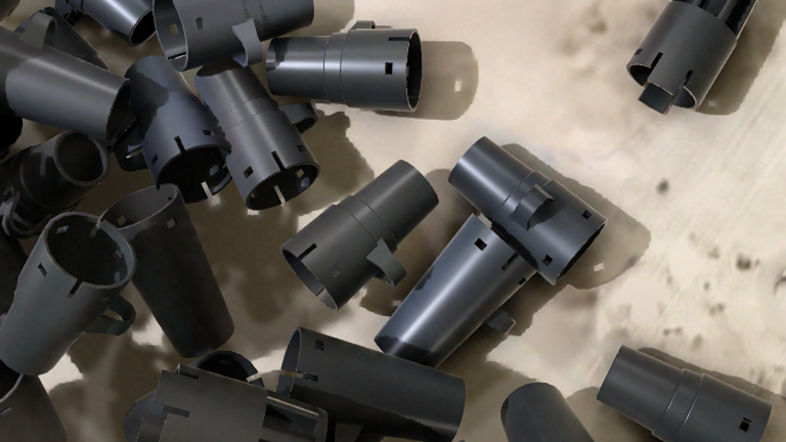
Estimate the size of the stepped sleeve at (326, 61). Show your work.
Actual span: about 4.9 cm
Edges: (266, 57), (422, 68)
Span in pixels = sqrt((422 - 266)^2 + (68 - 57)^2) = 156 px
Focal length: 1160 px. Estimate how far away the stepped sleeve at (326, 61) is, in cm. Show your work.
Depth = focal length * actual span / span in pixels = 1160 * 4.9 / 156 = 36.4 cm
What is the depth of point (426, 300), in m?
0.336
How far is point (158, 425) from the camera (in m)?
0.291
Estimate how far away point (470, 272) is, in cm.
33.3
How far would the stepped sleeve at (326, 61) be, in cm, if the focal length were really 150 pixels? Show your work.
Depth = focal length * actual span / span in pixels = 150 * 4.9 / 156 = 4.7 cm
